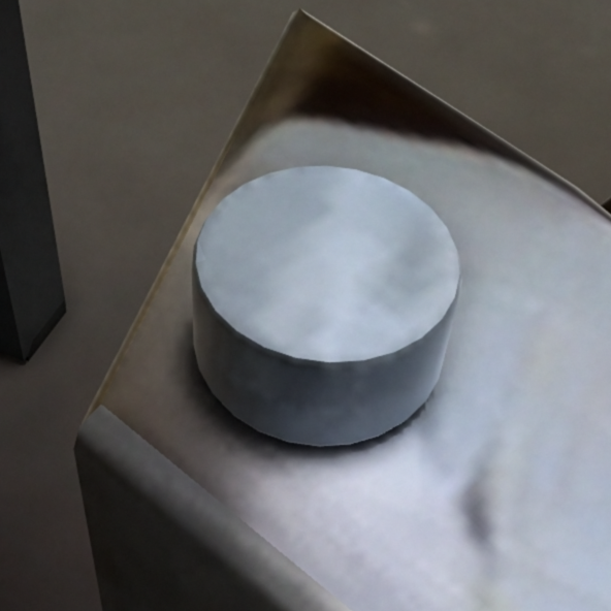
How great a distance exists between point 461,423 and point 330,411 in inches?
0.94

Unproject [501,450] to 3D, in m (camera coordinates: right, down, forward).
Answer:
(0.028, 0.021, 0.164)

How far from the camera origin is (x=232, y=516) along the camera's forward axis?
16.0 centimetres

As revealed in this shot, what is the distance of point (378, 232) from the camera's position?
0.160 m

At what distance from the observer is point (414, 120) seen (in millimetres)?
210

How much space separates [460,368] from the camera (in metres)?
0.173

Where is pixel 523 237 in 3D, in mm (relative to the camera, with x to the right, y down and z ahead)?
(37, -11, 192)

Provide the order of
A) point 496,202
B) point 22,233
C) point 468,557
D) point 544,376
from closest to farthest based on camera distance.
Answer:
point 468,557
point 544,376
point 496,202
point 22,233

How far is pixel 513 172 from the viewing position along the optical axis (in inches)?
7.95

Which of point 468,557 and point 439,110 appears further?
point 439,110

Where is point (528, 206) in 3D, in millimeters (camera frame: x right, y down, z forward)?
(39, -17, 197)

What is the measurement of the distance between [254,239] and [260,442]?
2.9 centimetres

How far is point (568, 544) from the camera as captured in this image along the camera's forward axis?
6.10 inches

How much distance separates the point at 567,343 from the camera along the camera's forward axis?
0.177 metres

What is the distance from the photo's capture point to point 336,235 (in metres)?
0.159

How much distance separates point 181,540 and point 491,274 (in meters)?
0.066

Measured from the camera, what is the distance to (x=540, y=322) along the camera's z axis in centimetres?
18.0

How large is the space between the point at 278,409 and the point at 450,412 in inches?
1.12

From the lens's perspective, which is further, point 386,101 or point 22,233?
point 22,233

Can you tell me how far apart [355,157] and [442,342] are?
0.187ft

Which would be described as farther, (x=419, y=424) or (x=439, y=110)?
(x=439, y=110)

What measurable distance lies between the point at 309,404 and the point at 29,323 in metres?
0.451

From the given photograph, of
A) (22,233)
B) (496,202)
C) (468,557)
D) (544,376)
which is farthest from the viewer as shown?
(22,233)
